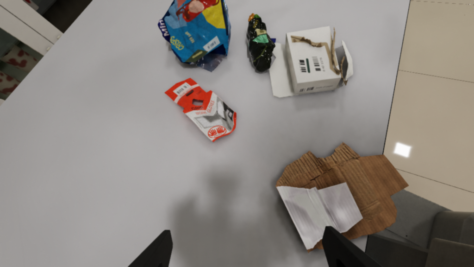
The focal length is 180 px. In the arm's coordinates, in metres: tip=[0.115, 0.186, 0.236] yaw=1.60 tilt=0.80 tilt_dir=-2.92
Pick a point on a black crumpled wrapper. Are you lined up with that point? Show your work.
Black crumpled wrapper: at (264, 53)
Spot straight below the gripper: (261, 218)
Offset right in the picture ≈ 0.016 m
Offset up in the picture ≈ 0.246 m
Picture right, in the arm's axes = (cos(yaw), sin(yaw)) = (cos(1.60), sin(1.60)) = (-0.029, 1.000)
Picture up, in the arm's axes = (-sin(yaw), cos(yaw)) = (-1.000, -0.029)
Move = offset right × picture right + offset up × picture up = 0.016 × (-0.029, 1.000) + 0.246 × (-1.000, -0.029) = (-0.246, 0.009) m
Goal = tip + move = (0.115, 0.186) + (-0.246, 0.009) = (-0.131, 0.195) m
Length of the move = √((-0.246)² + 0.009²) = 0.246 m
Lined up (within 0.02 m)? 0.246 ≥ 0.02, so no
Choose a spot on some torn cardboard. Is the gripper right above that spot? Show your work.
Torn cardboard: at (321, 191)
Spot straight below the gripper: (261, 218)
Offset right in the picture ≈ 0.074 m
Offset up in the picture ≈ 0.032 m
Picture right, in the arm's axes = (cos(yaw), sin(yaw)) = (cos(1.60), sin(1.60)) = (-0.029, 1.000)
Picture up, in the arm's axes = (-sin(yaw), cos(yaw)) = (-1.000, -0.029)
Move = offset right × picture right + offset up × picture up = 0.074 × (-0.029, 1.000) + 0.032 × (-1.000, -0.029) = (-0.034, 0.073) m
Goal = tip + move = (0.115, 0.186) + (-0.034, 0.073) = (0.081, 0.259) m
Length of the move = √((-0.034)² + 0.073²) = 0.081 m
Lined up (within 0.02 m)? 0.081 ≥ 0.02, so no
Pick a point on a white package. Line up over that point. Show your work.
White package: at (298, 75)
Spot straight below the gripper: (261, 218)
Offset right in the picture ≈ 0.065 m
Offset up in the picture ≈ 0.192 m
Picture right, in the arm's axes = (cos(yaw), sin(yaw)) = (cos(1.60), sin(1.60)) = (-0.029, 1.000)
Picture up, in the arm's axes = (-sin(yaw), cos(yaw)) = (-1.000, -0.029)
Move = offset right × picture right + offset up × picture up = 0.065 × (-0.029, 1.000) + 0.192 × (-1.000, -0.029) = (-0.194, 0.059) m
Goal = tip + move = (0.115, 0.186) + (-0.194, 0.059) = (-0.079, 0.245) m
Length of the move = √((-0.194)² + 0.059²) = 0.203 m
Already lined up (within 0.02 m)? 0.203 ≥ 0.02, so no
